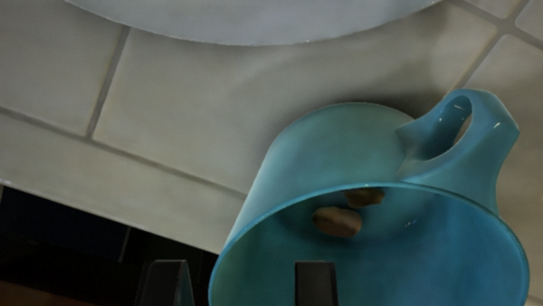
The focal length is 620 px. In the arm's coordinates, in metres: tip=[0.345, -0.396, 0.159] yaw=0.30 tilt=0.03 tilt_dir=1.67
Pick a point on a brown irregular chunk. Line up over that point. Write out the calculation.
Brown irregular chunk: pixel (366, 195)
Spot straight below the gripper: (261, 31)
Error right in the picture ~ 0.038 m
Error up in the picture ~ -0.061 m
Picture right, in the arm's axes = (cos(yaw), sin(yaw)) = (cos(0.30), sin(0.30)) = (0.955, 0.296)
Picture up, in the arm's axes = (-sin(yaw), cos(yaw)) = (-0.296, 0.955)
Move = error right * picture right + error up * picture up = 0.038 * (0.955, 0.296) + (-0.061) * (-0.296, 0.955) = (0.054, -0.047) m
New position = tip + move = (0.345, -0.396) + (0.054, -0.047) = (0.399, -0.443) m
Length of the move = sqrt(0.054**2 + (-0.047)**2) = 0.072 m
Lined up before the move (within 0.02 m)? 0.072 >= 0.02, so no
